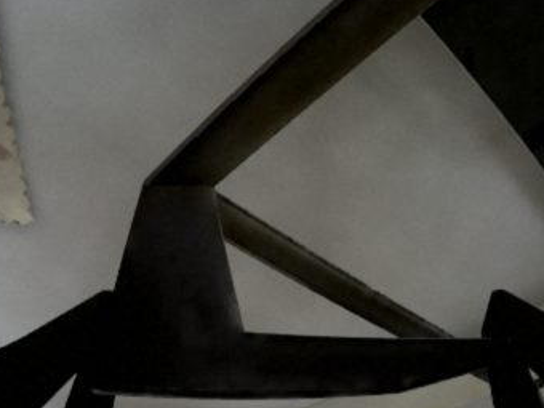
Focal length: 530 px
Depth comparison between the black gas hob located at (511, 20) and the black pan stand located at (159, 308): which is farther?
It's the black gas hob.

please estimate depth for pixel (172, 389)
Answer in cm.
Pixel (172, 389) sits about 9.6 centimetres away.

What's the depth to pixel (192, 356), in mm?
101 millimetres.

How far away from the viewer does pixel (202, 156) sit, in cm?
I'd say 12.8 centimetres.

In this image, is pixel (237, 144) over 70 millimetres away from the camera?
yes

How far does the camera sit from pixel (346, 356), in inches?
Estimated at 3.9 inches.

